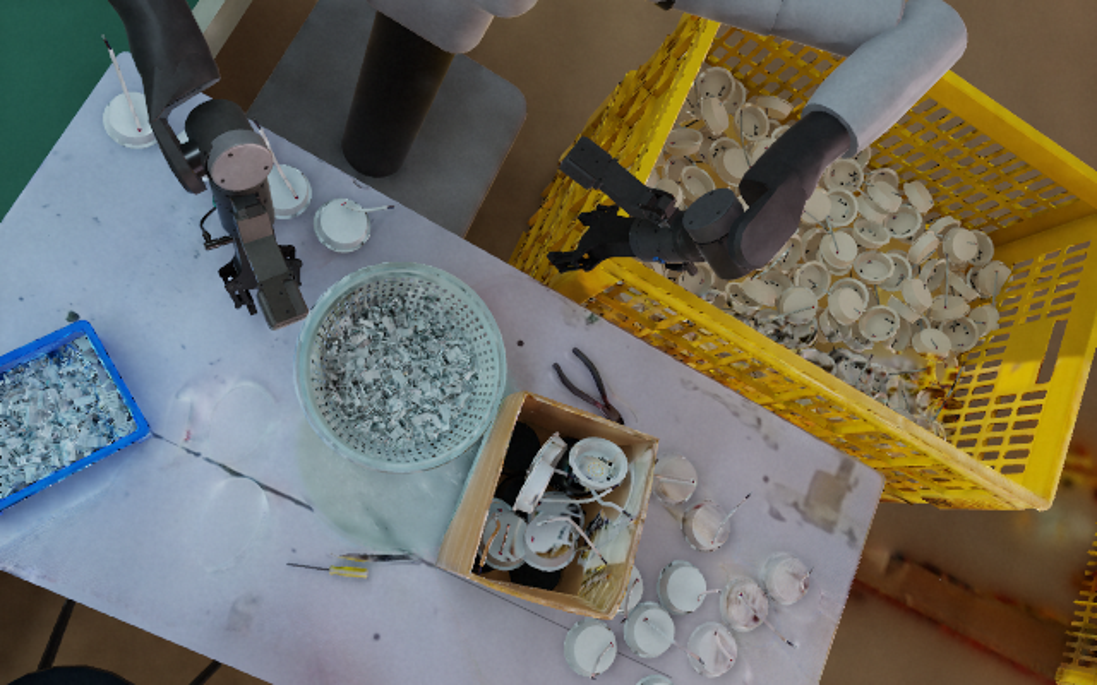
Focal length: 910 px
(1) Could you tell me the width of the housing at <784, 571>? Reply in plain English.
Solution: In reality, the housing at <784, 571> is 0.2 feet wide.
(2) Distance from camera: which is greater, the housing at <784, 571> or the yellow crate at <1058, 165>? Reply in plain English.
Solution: Between the housing at <784, 571> and the yellow crate at <1058, 165>, the more distant from the lens is the yellow crate.
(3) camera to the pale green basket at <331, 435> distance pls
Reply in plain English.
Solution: Seen from the camera, the pale green basket at <331, 435> lies at a depth of 3.5 feet.
